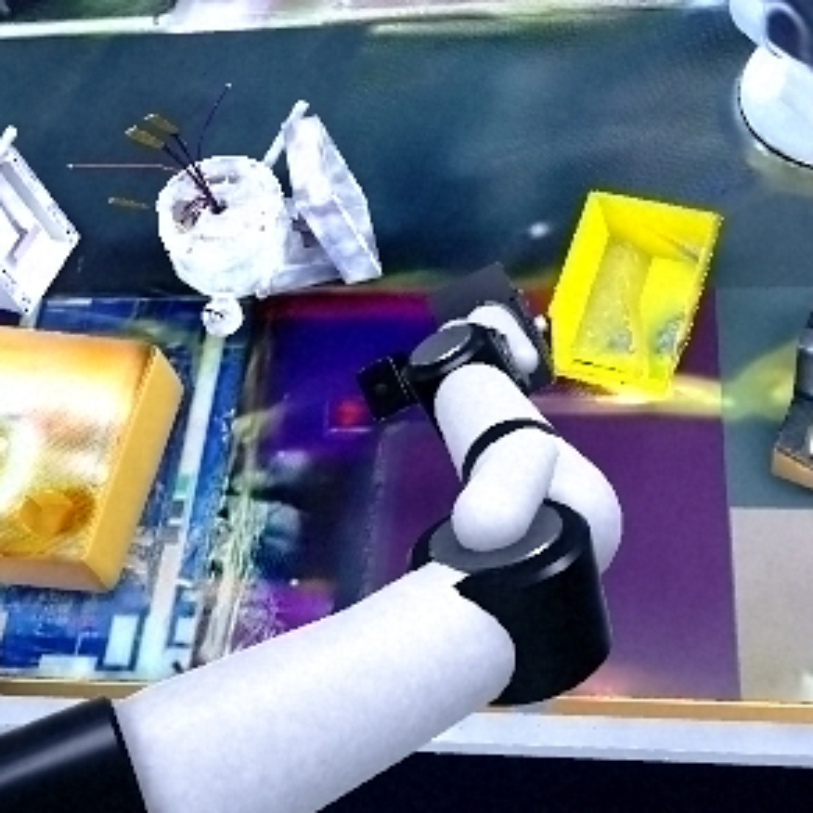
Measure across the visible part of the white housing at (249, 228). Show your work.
Real span ~ 20.1 cm
Edges: (173, 263), (356, 181)
Span in the image = sqrt((356 - 173)**2 + (263 - 181)**2) = 201 px
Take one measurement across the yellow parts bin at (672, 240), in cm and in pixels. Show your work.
Real span ~ 11.8 cm
Edges: (563, 273), (695, 310)
Span in the image = sqrt((695 - 563)**2 + (310 - 273)**2) = 137 px
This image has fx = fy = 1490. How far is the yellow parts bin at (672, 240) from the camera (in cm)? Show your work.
Depth = focal length * real span / span in the image = 1490 * 11.8 / 137 = 128.3 cm
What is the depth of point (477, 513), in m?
0.678
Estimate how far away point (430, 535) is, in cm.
71.5
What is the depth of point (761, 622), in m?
1.160
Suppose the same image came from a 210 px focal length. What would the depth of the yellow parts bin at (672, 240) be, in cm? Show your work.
Depth = focal length * real span / span in the image = 210 * 11.8 / 137 = 18.1 cm
